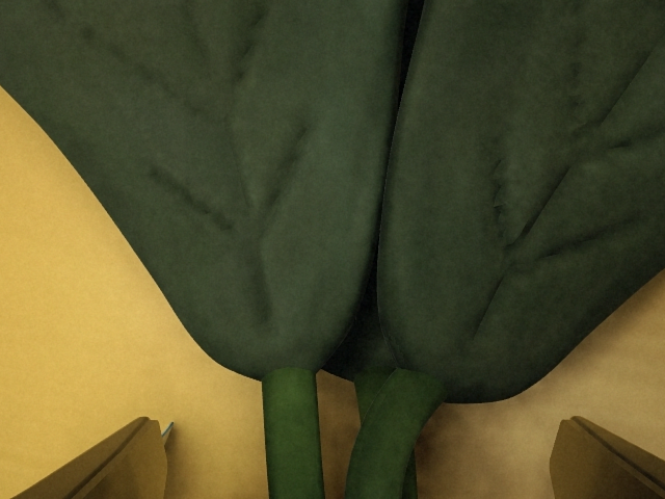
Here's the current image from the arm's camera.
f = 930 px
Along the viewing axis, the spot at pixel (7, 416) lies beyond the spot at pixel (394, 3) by 0.065 m.
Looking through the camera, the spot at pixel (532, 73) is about 0.107 m away.
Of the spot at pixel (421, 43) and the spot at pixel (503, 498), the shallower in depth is the spot at pixel (421, 43).
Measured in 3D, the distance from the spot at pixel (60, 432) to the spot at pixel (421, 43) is 0.105 m.
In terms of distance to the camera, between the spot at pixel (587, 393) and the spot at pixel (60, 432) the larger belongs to the spot at pixel (60, 432).
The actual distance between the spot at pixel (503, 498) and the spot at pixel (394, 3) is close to 0.086 m.
